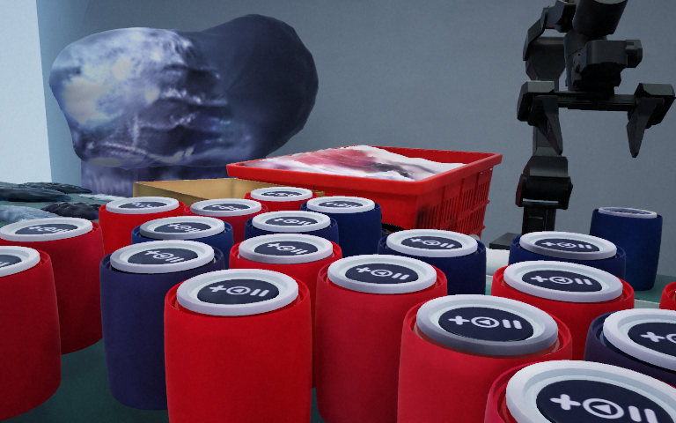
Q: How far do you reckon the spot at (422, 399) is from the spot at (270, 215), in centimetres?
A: 29.8 cm
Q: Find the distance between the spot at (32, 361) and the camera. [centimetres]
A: 38.4 cm
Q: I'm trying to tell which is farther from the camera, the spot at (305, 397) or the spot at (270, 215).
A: the spot at (270, 215)
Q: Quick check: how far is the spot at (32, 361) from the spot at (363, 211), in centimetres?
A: 31.7 cm
